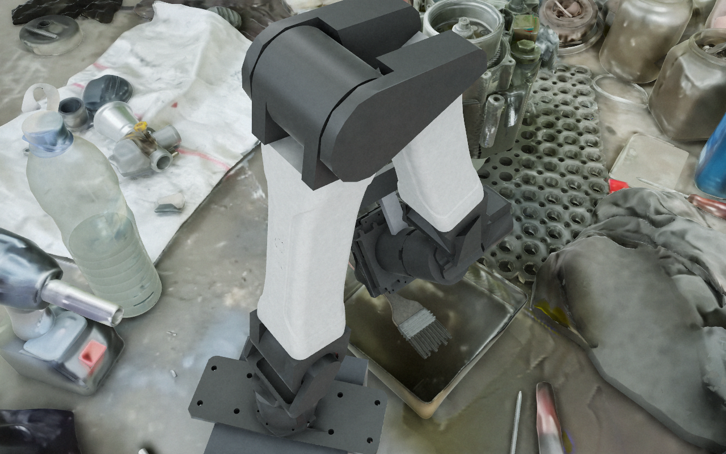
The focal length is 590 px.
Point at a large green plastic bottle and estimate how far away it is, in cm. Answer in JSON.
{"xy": [92, 224], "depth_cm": 66.6}
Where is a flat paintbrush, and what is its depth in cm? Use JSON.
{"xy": [415, 320], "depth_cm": 74.4}
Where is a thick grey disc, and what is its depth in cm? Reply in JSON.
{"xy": [39, 36], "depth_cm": 121.0}
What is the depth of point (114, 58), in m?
1.201
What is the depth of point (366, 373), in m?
0.663
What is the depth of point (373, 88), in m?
0.313
